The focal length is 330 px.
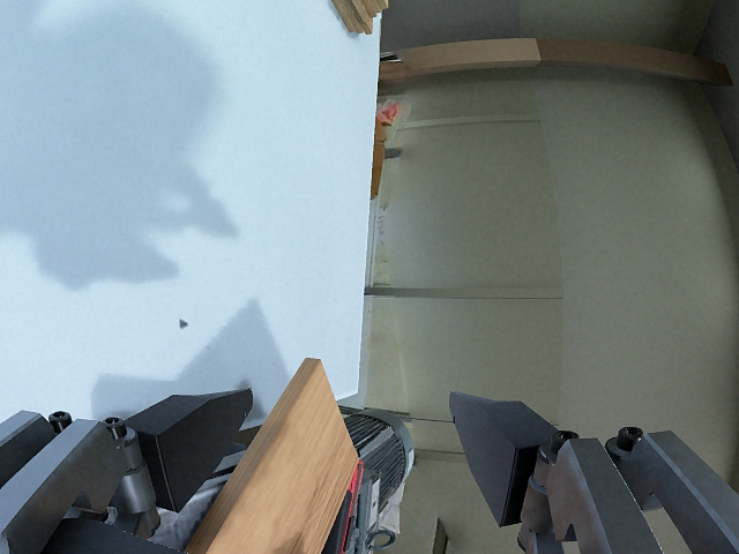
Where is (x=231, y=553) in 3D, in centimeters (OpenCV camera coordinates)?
(-6.5, 13.0, 11.0)

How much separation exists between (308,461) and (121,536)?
0.184m

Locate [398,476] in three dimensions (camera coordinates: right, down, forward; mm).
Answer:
(62, 422, 619)

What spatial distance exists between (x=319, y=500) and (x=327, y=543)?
11.5 centimetres

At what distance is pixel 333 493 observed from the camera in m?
0.213

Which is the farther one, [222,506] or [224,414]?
[222,506]

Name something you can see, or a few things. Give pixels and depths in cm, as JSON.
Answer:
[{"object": "tan board", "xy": [293, 441], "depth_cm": 17.1}]

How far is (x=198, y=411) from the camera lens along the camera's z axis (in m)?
0.070

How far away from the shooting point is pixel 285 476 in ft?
0.525

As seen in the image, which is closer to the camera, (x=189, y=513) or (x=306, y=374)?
(x=189, y=513)

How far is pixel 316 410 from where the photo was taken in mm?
198

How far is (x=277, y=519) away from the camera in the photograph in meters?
0.148

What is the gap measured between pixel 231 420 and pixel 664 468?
0.342ft

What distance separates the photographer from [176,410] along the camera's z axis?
0.067 meters

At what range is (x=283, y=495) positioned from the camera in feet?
0.511

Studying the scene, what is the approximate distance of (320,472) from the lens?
198 mm

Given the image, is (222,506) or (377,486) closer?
(222,506)

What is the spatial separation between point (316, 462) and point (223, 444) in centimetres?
13.4
